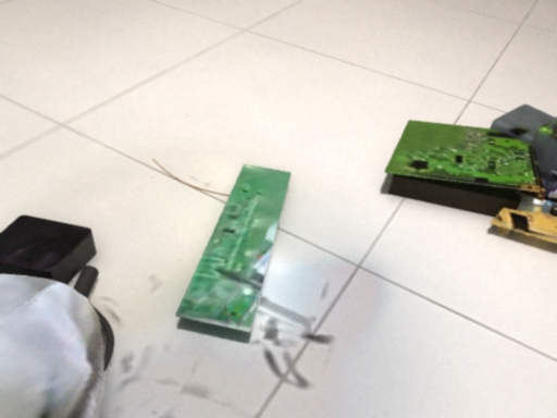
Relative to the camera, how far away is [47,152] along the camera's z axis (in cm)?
59.0

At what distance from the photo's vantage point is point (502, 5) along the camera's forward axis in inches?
44.20

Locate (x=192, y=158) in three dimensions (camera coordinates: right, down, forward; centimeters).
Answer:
(-10.7, -6.2, 60.2)

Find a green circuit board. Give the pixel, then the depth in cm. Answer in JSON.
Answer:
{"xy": [252, 216], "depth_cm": 50.0}

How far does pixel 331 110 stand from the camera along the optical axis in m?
0.713

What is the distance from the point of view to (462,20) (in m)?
1.035

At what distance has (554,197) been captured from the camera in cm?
53.5

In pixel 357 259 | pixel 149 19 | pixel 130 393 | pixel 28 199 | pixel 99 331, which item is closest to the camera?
pixel 130 393

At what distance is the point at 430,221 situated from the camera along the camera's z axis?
0.544 meters

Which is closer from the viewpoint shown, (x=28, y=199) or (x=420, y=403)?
(x=420, y=403)

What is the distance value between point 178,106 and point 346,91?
25.8cm

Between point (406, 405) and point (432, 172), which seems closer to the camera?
point (406, 405)

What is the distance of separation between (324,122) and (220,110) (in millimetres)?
149

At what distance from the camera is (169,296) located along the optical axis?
44.2 centimetres

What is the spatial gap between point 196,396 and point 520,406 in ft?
0.836

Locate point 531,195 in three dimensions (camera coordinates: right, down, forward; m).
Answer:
(0.270, -0.014, 0.520)

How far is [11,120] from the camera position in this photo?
0.637 metres

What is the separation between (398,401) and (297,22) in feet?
2.559
